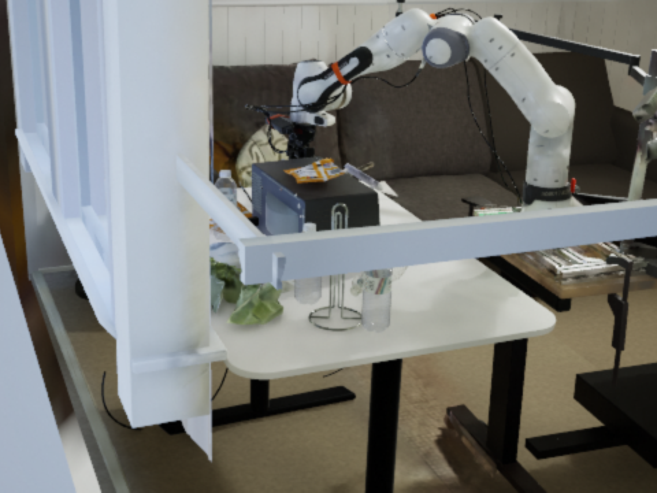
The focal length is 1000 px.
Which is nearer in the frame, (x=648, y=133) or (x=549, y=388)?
(x=648, y=133)

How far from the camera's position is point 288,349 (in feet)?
7.01

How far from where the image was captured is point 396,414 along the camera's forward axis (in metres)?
2.33

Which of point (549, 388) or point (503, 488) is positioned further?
point (549, 388)

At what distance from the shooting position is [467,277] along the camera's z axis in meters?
2.55

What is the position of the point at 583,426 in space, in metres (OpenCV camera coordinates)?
(0.852, 0.601, 3.322)

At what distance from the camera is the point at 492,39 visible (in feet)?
8.31

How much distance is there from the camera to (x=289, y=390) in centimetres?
347.9

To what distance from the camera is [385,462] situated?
2365 mm

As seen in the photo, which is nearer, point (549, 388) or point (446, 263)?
point (446, 263)

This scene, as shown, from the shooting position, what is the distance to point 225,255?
97.07 inches

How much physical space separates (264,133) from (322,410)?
50.55 inches

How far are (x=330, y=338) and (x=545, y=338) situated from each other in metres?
1.95

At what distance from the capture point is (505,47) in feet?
8.30

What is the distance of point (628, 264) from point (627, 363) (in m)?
1.44

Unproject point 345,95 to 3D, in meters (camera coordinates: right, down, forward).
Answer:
(0.048, -0.427, 2.815)

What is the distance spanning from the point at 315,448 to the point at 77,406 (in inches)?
32.64
